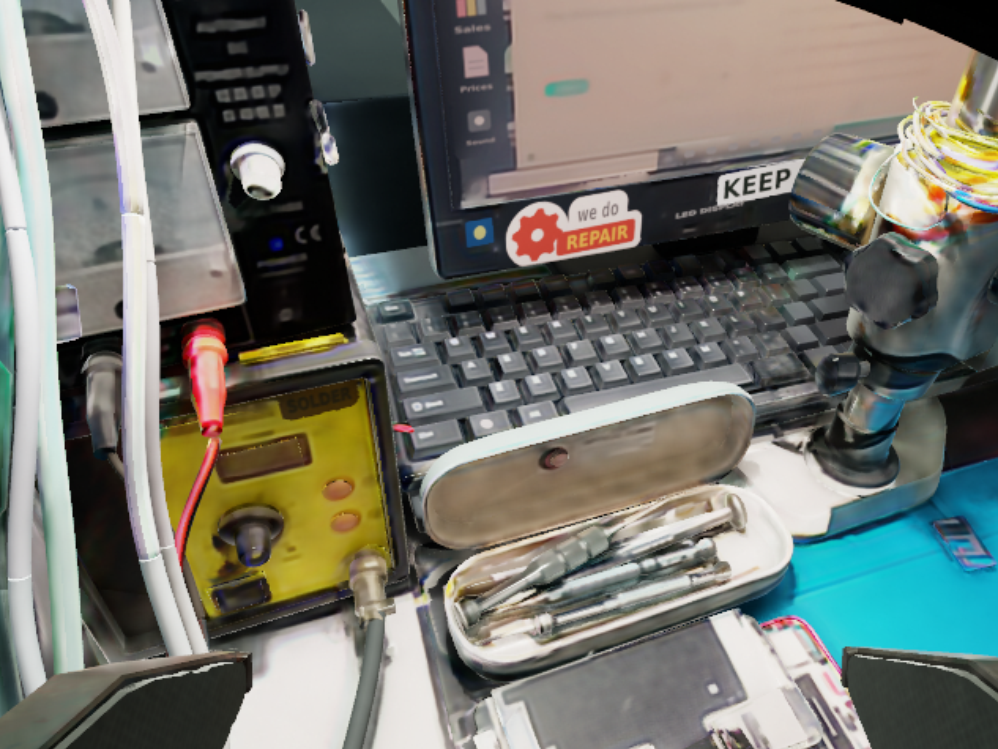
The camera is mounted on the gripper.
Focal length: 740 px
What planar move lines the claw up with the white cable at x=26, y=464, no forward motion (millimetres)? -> Move 86 mm left and 25 mm up to align with the white cable at x=26, y=464.
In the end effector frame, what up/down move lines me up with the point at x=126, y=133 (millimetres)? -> Jog 79 mm up.
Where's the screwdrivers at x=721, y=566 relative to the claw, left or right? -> right
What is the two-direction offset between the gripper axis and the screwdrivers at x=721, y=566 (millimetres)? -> In the tool frame, pointing the fingers straight at the screwdrivers at x=721, y=566 calls for a shift of 74 mm right and 68 mm down.
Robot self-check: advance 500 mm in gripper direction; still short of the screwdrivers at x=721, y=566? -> No
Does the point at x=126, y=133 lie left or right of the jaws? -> left
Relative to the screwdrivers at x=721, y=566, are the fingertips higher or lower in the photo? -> The fingertips are lower in the photo.
